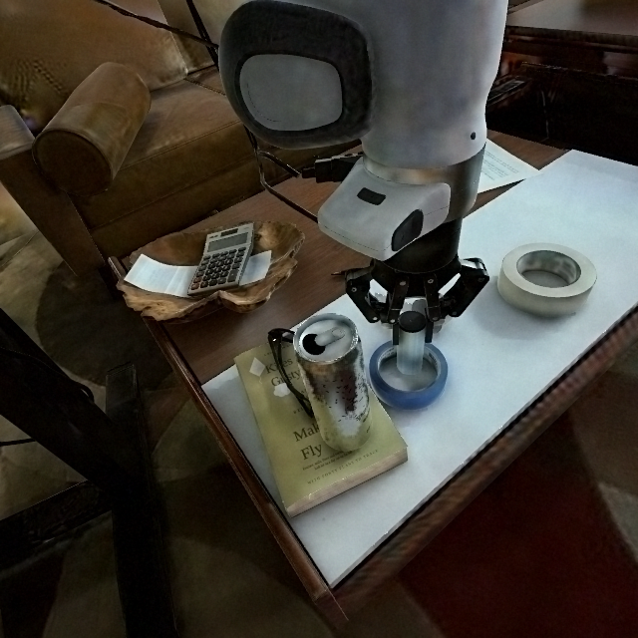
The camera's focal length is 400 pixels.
Distance of the bolster cushion at column 104, row 103 from the lens? I need it in m. 1.045 m
Looking at this photo, what's the depth of the white paper slip at column 145, row 279? I need it in m. 0.677 m
Could you check if the surface at column 38, row 72 is closer to the camera than 0.5 m? (Y/N) N
how much further back is the grey calculator at column 223, row 245 compared to the speckled cylinder at column 330, row 380
I need it in m. 0.378 m
What's the z-distance of the wooden dish at column 277, row 237 from the camera? I need it in m. 0.711 m
The surface at column 42, row 568 — depth? I need it in m. 0.804 m
I wonder if the surface at column 402, row 478 is further away from the camera than the surface at column 392, row 87. (Y/N) Y
What depth would a depth sensor at the camera report for the surface at column 472, row 507? I need it in m. 0.765 m
